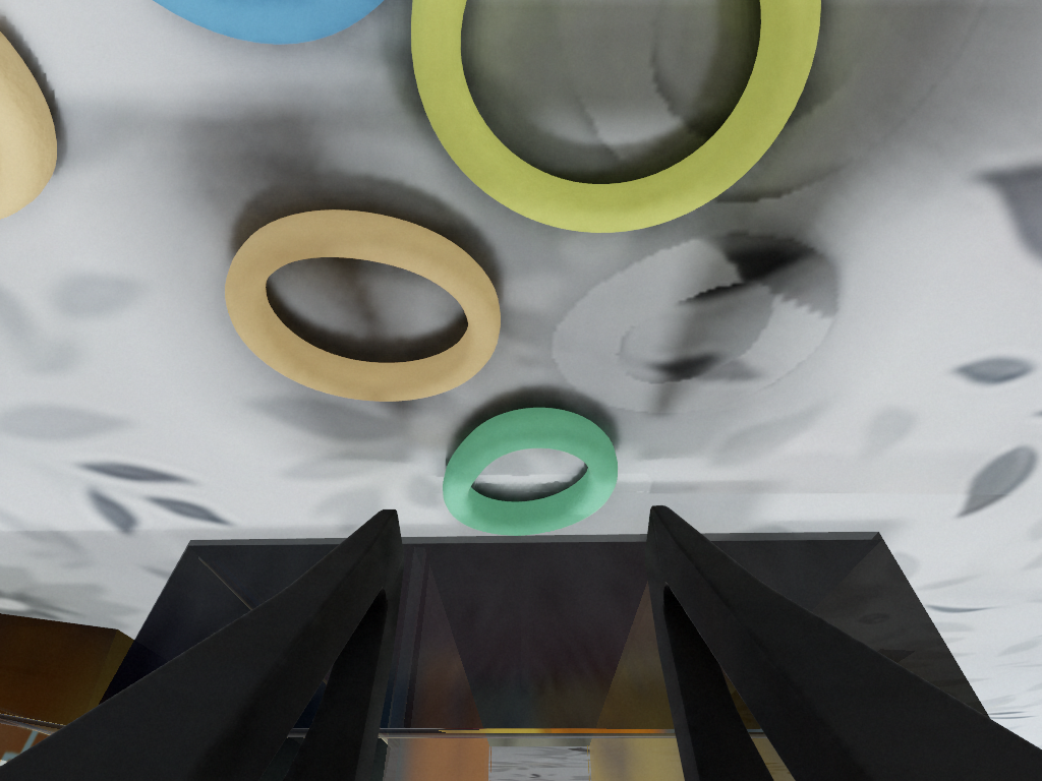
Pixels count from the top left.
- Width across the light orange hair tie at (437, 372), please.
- Something like 4.0cm.
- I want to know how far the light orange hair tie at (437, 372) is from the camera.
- It's about 10.0cm away.
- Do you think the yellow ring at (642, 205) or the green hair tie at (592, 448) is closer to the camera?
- It's the yellow ring.
